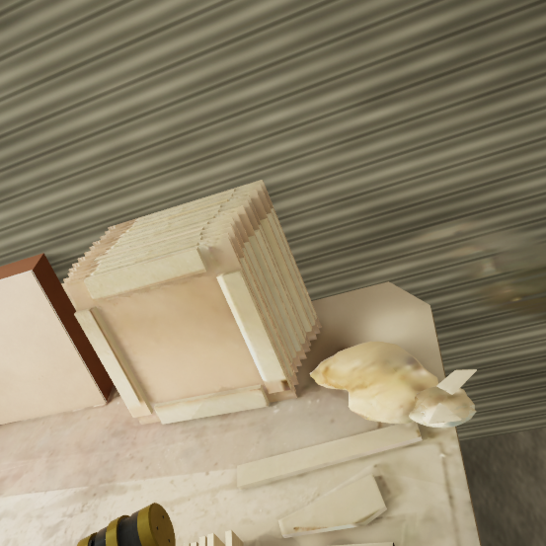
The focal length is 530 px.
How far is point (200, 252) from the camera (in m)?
1.17
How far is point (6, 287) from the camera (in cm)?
144.6
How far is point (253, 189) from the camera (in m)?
1.28
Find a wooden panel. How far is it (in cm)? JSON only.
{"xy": [263, 283], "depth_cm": 126.7}
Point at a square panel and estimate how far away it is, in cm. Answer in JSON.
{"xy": [17, 344], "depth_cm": 151.9}
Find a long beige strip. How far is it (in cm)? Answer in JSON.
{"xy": [284, 467], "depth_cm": 115.0}
